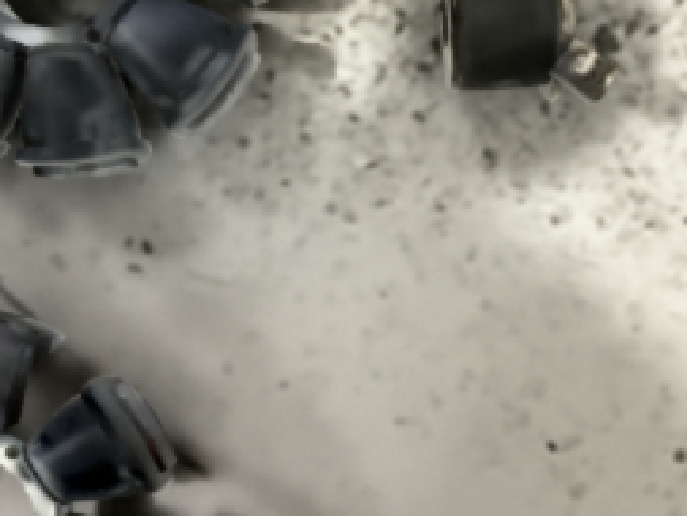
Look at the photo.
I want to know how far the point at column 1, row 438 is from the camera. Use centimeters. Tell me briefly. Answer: The camera is 19.2 cm from the point at column 1, row 438.
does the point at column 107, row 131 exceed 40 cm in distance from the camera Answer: No.
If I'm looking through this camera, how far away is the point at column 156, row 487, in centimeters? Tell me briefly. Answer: The camera is 18.9 cm from the point at column 156, row 487.
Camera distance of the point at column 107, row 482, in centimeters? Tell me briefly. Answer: Estimated at 18.8 cm.
